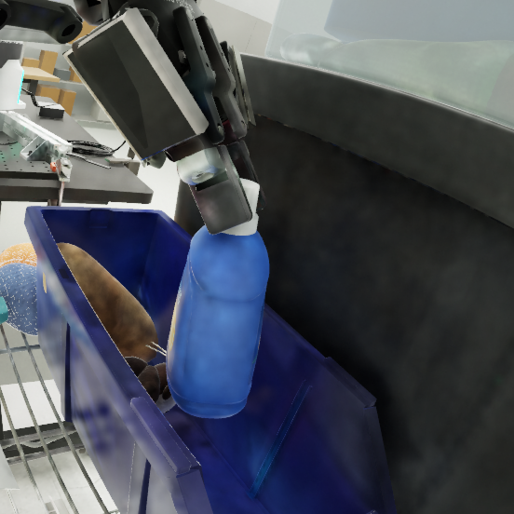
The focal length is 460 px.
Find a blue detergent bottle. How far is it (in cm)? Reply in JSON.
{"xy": [204, 351], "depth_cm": 21.8}
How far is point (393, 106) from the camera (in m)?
0.209
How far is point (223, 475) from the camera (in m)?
0.333
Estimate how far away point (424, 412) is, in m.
0.258
